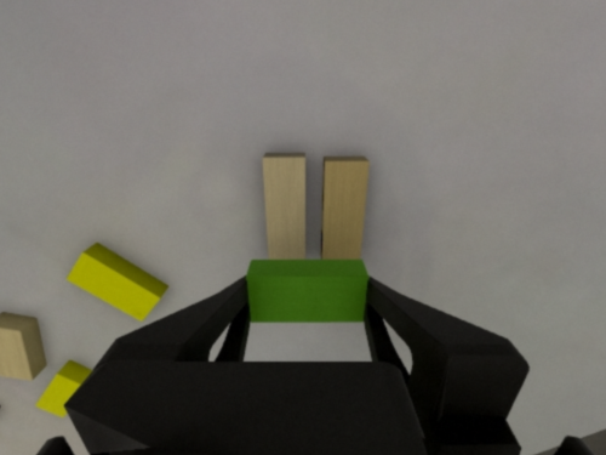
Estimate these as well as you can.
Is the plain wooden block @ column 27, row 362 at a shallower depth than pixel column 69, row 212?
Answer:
No
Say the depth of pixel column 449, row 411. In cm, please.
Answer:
About 7.4 cm
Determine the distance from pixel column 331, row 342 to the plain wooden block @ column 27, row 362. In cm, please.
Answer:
About 24.6 cm
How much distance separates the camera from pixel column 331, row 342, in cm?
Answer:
About 23.9 cm
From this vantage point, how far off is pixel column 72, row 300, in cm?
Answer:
About 22.2 cm
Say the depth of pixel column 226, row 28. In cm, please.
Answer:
About 14.6 cm
